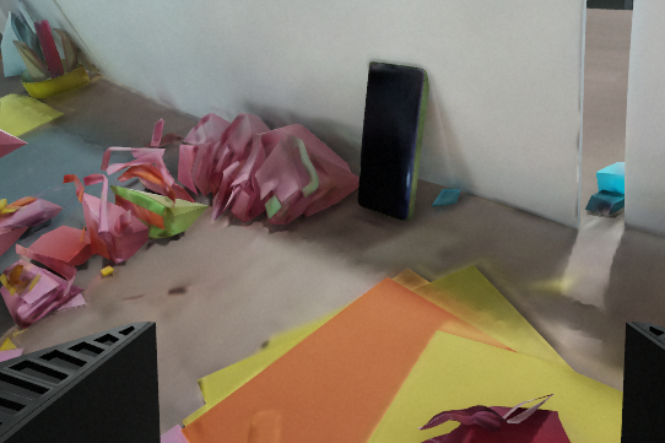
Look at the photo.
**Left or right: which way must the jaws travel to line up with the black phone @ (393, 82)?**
right

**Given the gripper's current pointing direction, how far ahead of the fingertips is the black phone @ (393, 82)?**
43.1 cm

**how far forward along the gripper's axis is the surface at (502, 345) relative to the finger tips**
27.8 cm

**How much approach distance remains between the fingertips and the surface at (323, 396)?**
26.3 cm

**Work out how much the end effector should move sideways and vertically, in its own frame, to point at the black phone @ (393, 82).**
1.2 cm to the right, then 11.8 cm up

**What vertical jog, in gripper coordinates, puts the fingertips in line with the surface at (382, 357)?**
11.4 cm down

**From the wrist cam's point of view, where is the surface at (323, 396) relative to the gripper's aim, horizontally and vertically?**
4.4 cm to the left, then 13.5 cm down

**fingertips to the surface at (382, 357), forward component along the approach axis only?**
28.6 cm

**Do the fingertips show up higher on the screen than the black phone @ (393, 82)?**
no

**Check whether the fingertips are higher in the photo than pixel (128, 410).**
yes

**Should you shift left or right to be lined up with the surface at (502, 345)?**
right

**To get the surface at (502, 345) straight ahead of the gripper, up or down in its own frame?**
down

